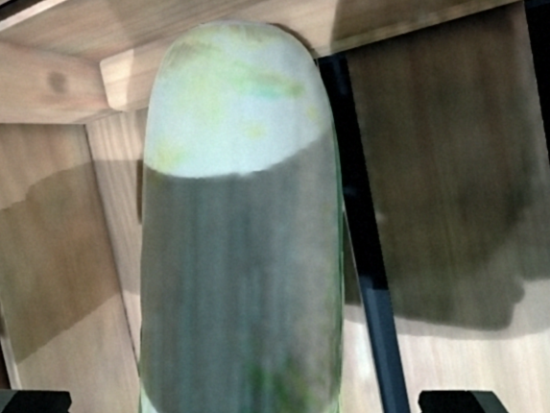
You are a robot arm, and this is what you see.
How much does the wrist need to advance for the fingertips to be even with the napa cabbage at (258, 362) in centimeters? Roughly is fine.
2
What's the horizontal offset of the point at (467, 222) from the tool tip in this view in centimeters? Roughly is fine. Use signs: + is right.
+8
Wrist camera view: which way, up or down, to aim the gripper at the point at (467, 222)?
up
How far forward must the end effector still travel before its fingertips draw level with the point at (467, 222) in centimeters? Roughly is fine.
6
